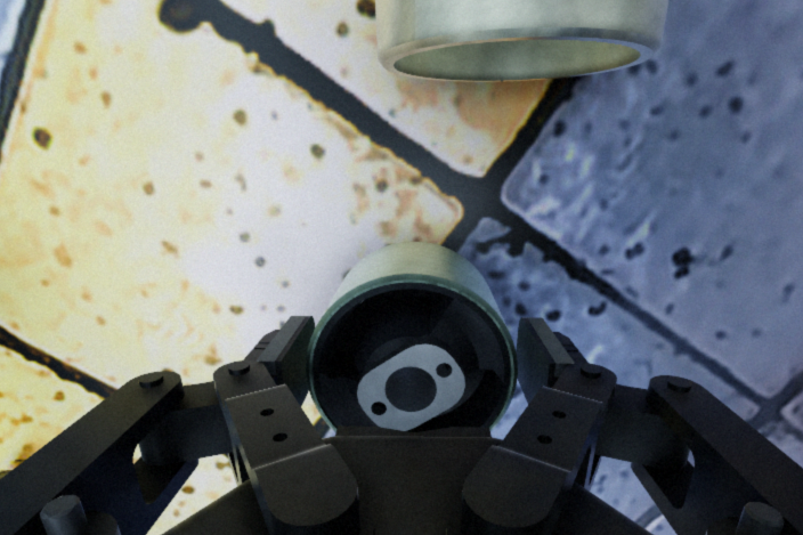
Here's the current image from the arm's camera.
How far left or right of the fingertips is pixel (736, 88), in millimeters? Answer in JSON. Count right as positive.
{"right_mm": 105}
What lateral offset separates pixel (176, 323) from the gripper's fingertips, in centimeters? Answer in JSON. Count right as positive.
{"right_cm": -9.8}
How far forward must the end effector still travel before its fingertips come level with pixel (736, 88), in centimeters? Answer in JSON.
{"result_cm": 2.5}
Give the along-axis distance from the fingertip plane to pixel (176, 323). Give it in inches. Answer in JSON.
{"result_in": 1.0}
